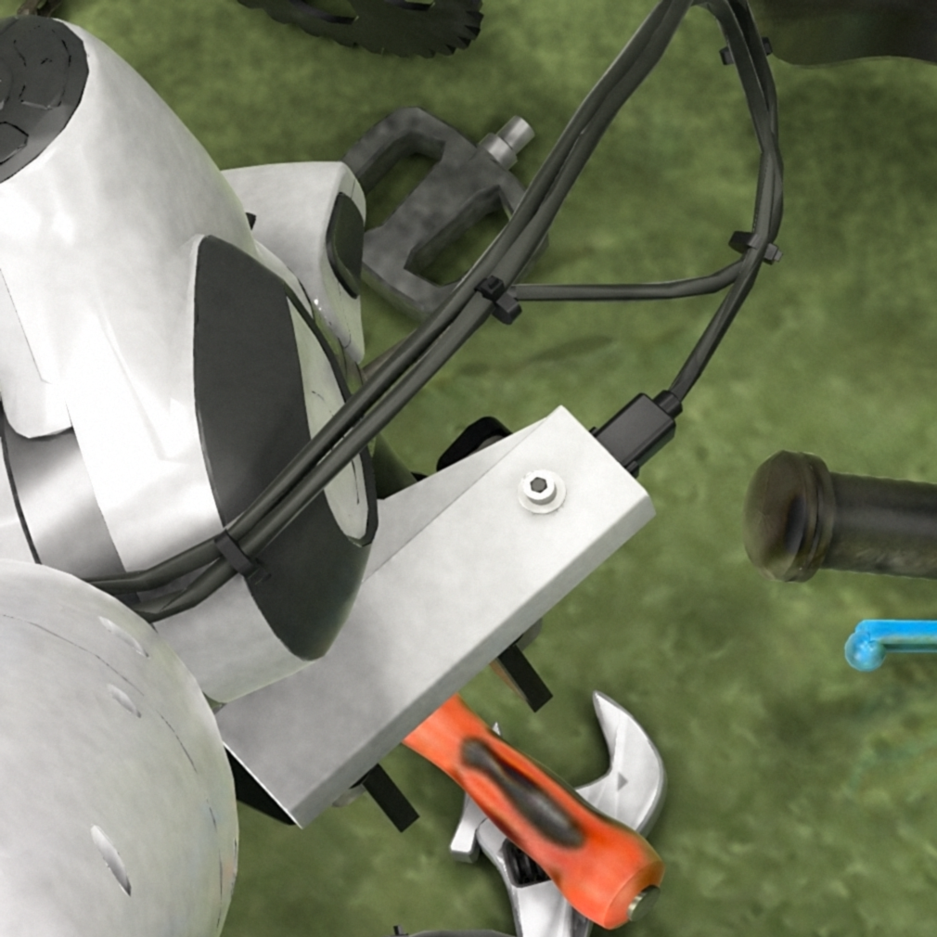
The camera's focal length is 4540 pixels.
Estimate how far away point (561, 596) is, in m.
1.244
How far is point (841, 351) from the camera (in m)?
1.564
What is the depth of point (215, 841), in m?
0.892
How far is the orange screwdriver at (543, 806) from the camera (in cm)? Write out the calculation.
True size ≈ 2.6 cm
Endpoints: (511, 841), (566, 783)
Apparent size = √((566 - 511)² + (841 - 783)²) = 80 px
Distance = focal length × true size / apparent size = 4540 × 2.6 / 80 = 147.6 cm
